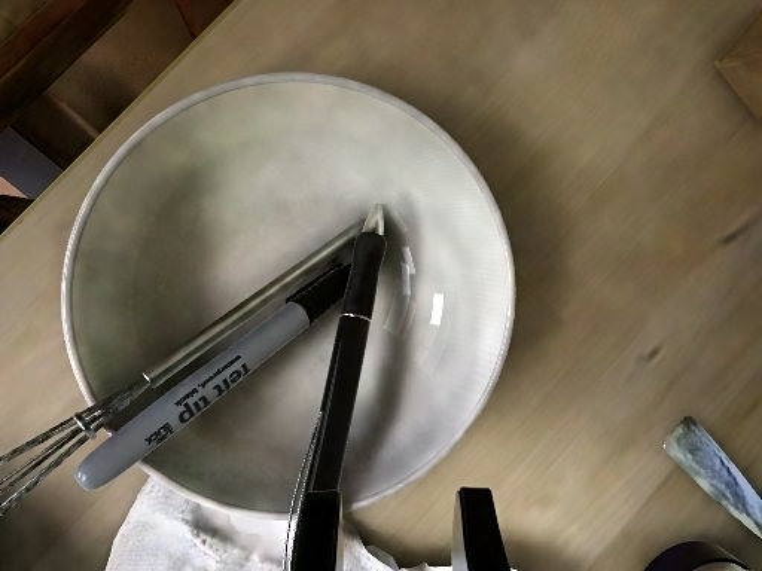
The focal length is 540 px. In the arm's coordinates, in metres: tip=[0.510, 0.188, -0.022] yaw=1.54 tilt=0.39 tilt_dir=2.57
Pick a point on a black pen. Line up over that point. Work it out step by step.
Black pen: at (350, 365)
Going straight down, the gripper lands at: (351, 414)
Offset right in the picture ≈ 0.001 m
Offset up in the picture ≈ 0.016 m
Picture right, in the arm's axes = (cos(yaw), sin(yaw)) = (cos(1.54), sin(1.54)) = (0.031, 1.000)
Picture up, in the arm's axes = (-sin(yaw), cos(yaw)) = (-1.000, 0.031)
Move = offset right × picture right + offset up × picture up = 0.001 × (0.031, 1.000) + 0.016 × (-1.000, 0.031) = (-0.016, 0.001) m
New position = tip + move = (0.510, 0.188) + (-0.016, 0.001) = (0.494, 0.189) m
Distance to move = √((-0.016)² + 0.001²) = 0.016 m
Lined up before the move (within 0.02 m)? 0.016 < 0.02, so yes
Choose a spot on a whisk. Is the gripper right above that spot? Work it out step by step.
Whisk: at (201, 345)
Going straight down, the gripper lands at: (351, 414)
Offset right in the picture ≈ -0.047 m
Offset up in the picture ≈ 0.026 m
Picture right, in the arm's axes = (cos(yaw), sin(yaw)) = (cos(1.54), sin(1.54)) = (0.031, 1.000)
Picture up, in the arm's axes = (-sin(yaw), cos(yaw)) = (-1.000, 0.031)
Move = offset right × picture right + offset up × picture up = -0.047 × (0.031, 1.000) + 0.026 × (-1.000, 0.031) = (-0.027, -0.046) m
New position = tip + move = (0.510, 0.188) + (-0.027, -0.046) = (0.483, 0.142) m
Distance to move = √((-0.027)² + (-0.046)²) = 0.053 m
Lined up (within 0.02 m)? 0.053 ≥ 0.02, so no
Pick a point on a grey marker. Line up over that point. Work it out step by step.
Grey marker: at (197, 399)
Going straight down, the gripper lands at: (351, 414)
Offset right in the picture ≈ -0.048 m
Offset up in the picture ≈ 0.010 m
Picture right, in the arm's axes = (cos(yaw), sin(yaw)) = (cos(1.54), sin(1.54)) = (0.031, 1.000)
Picture up, in the arm's axes = (-sin(yaw), cos(yaw)) = (-1.000, 0.031)
Move = offset right × picture right + offset up × picture up = -0.048 × (0.031, 1.000) + 0.010 × (-1.000, 0.031) = (-0.011, -0.048) m
New position = tip + move = (0.510, 0.188) + (-0.011, -0.048) = (0.499, 0.140) m
Distance to move = √((-0.011)² + (-0.048)²) = 0.049 m
Lined up before the move (within 0.02 m)? 0.049 ≥ 0.02, so no
